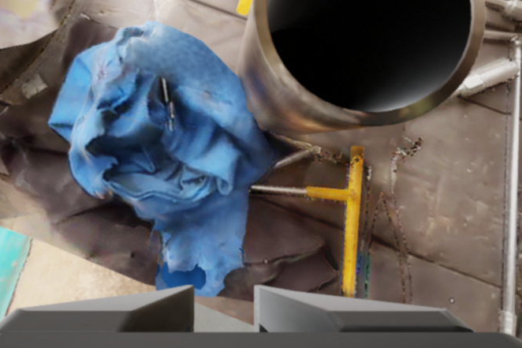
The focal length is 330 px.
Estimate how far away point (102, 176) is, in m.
0.21
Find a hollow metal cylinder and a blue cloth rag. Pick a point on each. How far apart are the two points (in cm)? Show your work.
Hollow metal cylinder: pixel (326, 35), depth ≈ 26.7 cm
Blue cloth rag: pixel (112, 91), depth ≈ 20.0 cm
Gap across the image ≈ 15.9 cm
Depth gap = 26.7 - 20.0 = 6.7 cm
Straight-line distance = sqrt(gap across the image^2 + depth gap^2) = sqrt(15.9^2 + 6.7^2) = 17.3 cm
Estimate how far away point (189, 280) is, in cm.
24.8
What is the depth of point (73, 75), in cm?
24.4
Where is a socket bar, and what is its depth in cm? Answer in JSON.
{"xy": [505, 73], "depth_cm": 26.3}
